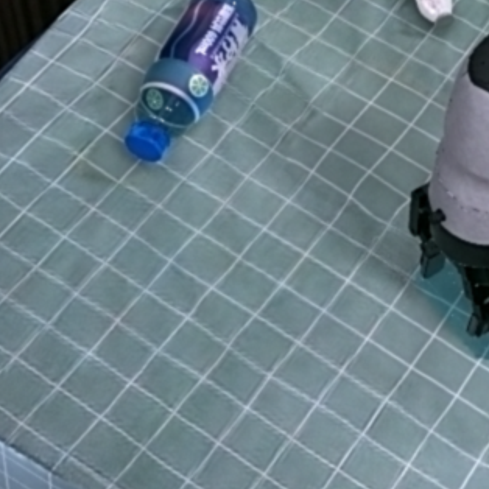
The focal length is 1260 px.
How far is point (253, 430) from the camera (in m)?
1.066
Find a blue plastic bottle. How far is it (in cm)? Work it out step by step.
Pixel: (206, 56)
Edge pixels: (165, 42), (227, 76)
Apparent span = √((227 − 165)² + (76 − 42)²) = 71 px
Actual span ≈ 6.9 cm
Distance from the camera = focal length × actual span / apparent span = 1260 × 6.9 / 71 = 122.5 cm
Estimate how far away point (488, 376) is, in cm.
112.1
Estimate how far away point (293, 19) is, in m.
1.356
